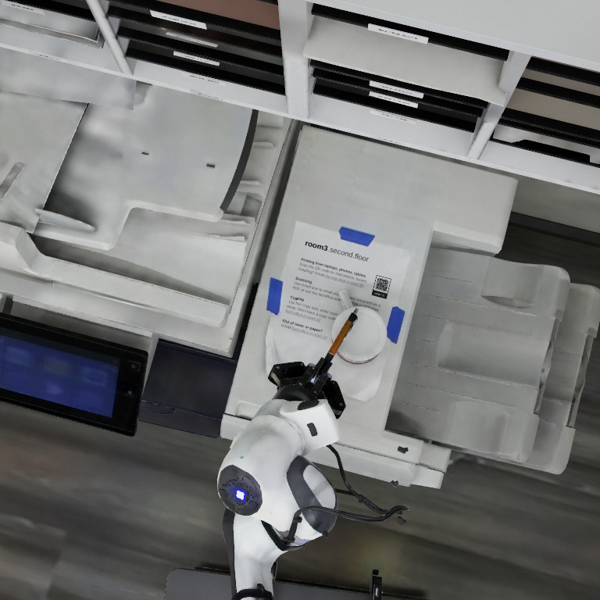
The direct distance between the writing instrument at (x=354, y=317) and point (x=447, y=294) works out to 28 centimeters.
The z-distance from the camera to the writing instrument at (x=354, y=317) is 172 centimeters.
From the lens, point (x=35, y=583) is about 277 centimeters away.
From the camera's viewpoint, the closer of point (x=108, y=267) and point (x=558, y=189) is point (x=108, y=267).
